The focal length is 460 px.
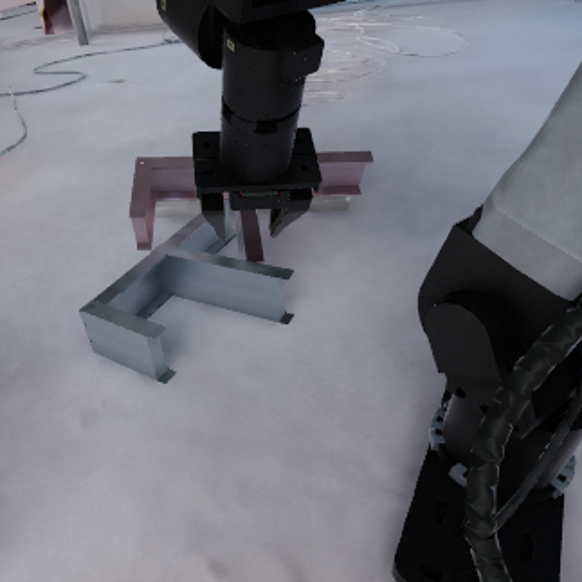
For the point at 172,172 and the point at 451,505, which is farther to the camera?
the point at 172,172

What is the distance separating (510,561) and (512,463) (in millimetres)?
47

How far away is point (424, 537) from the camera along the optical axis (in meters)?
0.250

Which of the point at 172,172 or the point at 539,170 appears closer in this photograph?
the point at 539,170

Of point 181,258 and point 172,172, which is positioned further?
point 172,172

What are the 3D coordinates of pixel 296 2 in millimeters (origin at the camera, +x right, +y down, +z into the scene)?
(-2, -162, 282)

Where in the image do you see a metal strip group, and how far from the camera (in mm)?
(172,182), 507 mm

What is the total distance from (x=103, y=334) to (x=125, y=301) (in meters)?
0.056

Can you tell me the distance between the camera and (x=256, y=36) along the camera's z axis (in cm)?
28.7

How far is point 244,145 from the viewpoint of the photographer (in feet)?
1.130

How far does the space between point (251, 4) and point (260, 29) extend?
0.096 ft

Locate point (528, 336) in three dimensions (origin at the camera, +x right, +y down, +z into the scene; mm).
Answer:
(95, 20, 215)

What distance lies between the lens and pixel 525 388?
0.179 m

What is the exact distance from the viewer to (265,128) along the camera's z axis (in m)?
0.339

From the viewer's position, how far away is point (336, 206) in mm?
594

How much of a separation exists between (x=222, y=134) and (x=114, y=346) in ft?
0.614

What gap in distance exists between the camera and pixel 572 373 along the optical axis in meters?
0.251

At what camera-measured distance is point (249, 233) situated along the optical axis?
17.20 inches
